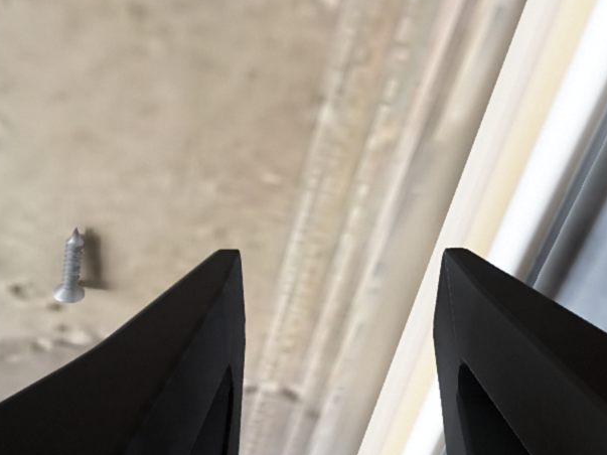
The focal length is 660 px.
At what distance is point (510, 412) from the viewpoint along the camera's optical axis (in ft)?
0.186

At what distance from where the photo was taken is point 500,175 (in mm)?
129

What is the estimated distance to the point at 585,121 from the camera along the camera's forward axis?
0.100 m

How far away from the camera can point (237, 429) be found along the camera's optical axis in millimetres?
78

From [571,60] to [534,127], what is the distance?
1.4 centimetres

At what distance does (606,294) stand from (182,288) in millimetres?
85

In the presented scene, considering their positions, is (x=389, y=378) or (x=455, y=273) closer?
(x=455, y=273)

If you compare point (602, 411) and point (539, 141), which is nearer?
point (602, 411)

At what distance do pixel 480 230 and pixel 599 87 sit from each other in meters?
0.044

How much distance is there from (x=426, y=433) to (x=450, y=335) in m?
0.078

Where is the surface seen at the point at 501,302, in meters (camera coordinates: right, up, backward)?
(0.018, -0.007, -0.060)

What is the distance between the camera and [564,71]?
10.9cm

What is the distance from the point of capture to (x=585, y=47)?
0.104m

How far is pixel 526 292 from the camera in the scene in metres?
0.063

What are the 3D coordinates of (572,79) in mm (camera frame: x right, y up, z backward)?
(43, 24, -106)

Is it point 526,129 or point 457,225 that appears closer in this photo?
point 526,129

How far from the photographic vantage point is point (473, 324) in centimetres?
6.7
